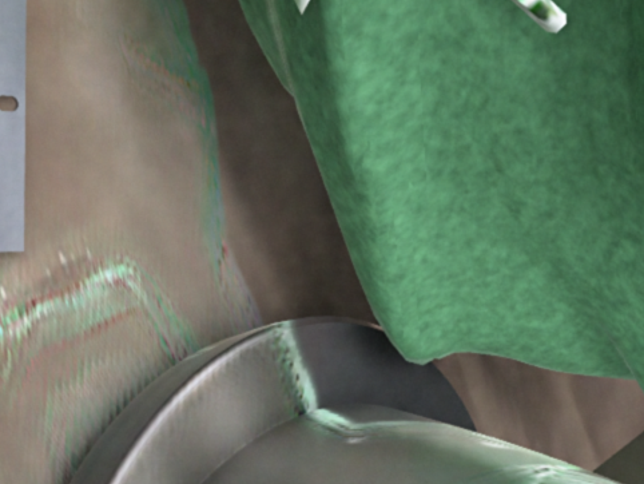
Input: Could you estimate how far the point at column 587, row 8 is from the camera? Use cm.
Output: approximately 16.9 centimeters
Input: Identify the one closer to the camera: the point at column 485, row 23 or the point at column 461, row 264.
Output: the point at column 485, row 23
Input: How far from the camera would you say the point at column 198, row 415 is? Use cm.
Output: approximately 22.0 centimeters
